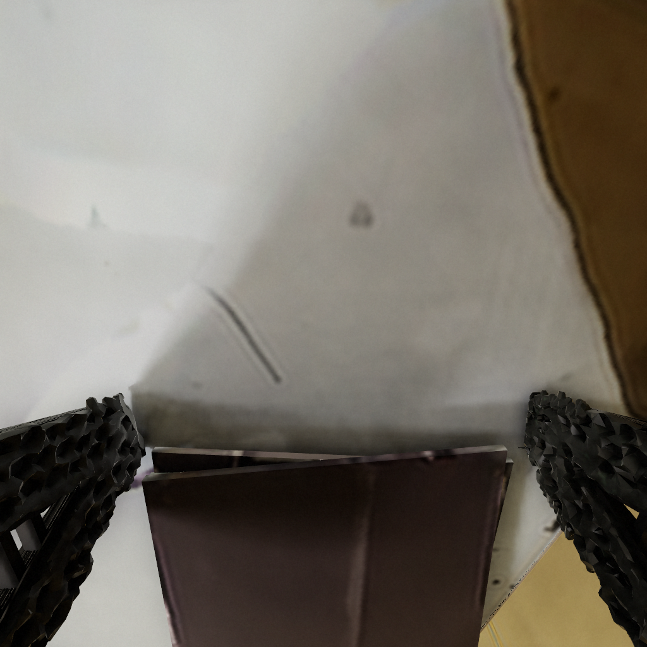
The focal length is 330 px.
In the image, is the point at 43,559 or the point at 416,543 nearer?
the point at 43,559

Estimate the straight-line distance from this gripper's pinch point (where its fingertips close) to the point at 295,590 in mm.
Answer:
42

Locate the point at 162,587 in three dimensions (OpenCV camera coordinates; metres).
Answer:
(-0.038, 0.063, 0.079)

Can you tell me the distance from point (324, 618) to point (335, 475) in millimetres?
45

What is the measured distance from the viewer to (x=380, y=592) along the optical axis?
0.080 meters

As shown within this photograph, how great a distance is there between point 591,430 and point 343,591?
0.066 meters

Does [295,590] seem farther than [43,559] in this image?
Yes

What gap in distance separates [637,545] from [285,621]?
7.8cm

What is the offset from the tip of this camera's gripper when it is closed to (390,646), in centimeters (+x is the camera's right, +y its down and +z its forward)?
(1.5, 6.1, 0.8)

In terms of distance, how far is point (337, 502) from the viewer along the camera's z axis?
7.2 cm

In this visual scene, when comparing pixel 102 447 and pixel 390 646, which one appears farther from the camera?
pixel 390 646

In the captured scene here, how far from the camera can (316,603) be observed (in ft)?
0.267

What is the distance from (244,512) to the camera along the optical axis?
0.072m

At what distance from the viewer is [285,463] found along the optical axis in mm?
70

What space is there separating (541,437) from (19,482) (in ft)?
0.316

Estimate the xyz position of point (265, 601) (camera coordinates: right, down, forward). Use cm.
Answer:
(-1.4, 6.8, 8.1)

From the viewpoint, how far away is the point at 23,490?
50 mm

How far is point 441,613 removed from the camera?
83 millimetres

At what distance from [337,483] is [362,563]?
0.024 metres

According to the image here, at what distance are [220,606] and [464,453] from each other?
70 millimetres

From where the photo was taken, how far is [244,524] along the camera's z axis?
0.073 metres

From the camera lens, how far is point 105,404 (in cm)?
6.7

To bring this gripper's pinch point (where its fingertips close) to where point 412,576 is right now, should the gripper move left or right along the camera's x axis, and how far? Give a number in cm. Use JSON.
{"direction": "right", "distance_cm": 1.9}

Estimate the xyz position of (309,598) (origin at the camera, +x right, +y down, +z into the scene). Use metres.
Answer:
(-0.003, 0.067, 0.081)
